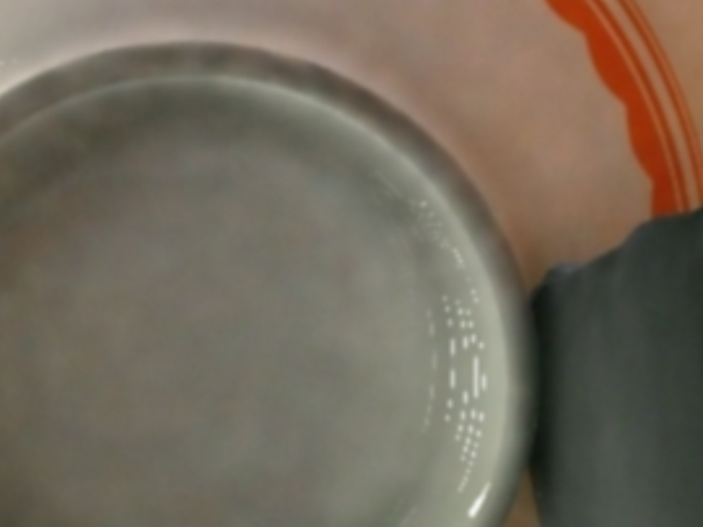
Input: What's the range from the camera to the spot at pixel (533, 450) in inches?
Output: It's 4.4 in away.
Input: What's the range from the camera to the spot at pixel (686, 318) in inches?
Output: It's 3.0 in away.
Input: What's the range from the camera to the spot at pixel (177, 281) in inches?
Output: It's 4.3 in away.
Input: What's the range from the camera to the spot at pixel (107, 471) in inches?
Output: It's 4.4 in away.
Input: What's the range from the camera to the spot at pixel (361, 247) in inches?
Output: It's 4.3 in away.
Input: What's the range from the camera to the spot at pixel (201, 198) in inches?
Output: It's 4.3 in away.
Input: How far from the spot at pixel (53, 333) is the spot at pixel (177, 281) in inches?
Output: I'd say 0.4 in.
